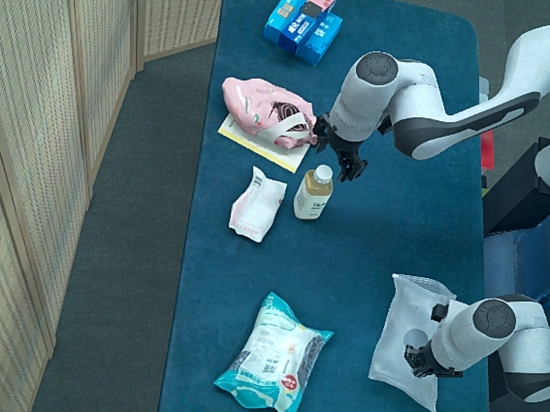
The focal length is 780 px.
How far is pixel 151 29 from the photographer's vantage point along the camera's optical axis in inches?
101.13

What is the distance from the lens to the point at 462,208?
6.168ft

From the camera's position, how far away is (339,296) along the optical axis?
1712mm

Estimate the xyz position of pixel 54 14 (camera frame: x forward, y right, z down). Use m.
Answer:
(1.524, -0.429, -0.374)

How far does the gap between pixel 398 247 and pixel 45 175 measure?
2.655 feet

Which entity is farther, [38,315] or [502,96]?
[38,315]

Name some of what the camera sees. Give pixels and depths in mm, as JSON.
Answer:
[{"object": "blue box", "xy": [309, 52], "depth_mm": 1957}, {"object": "pink fabric", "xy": [271, 118], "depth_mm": 1778}]

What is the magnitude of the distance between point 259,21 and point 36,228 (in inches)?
30.44

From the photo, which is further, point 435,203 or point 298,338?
point 435,203

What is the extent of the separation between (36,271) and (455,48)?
48.40 inches

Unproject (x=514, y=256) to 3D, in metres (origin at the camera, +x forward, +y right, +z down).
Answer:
(2.032, 0.629, 0.132)

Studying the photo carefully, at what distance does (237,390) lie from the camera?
1.553 metres

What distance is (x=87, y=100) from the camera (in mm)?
2105

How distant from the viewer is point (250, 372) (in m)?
1.561

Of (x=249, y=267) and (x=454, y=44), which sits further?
(x=454, y=44)

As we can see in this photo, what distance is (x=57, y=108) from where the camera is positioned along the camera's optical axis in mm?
1716

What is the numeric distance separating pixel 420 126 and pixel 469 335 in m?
0.364

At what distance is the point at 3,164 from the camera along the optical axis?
1.307 meters
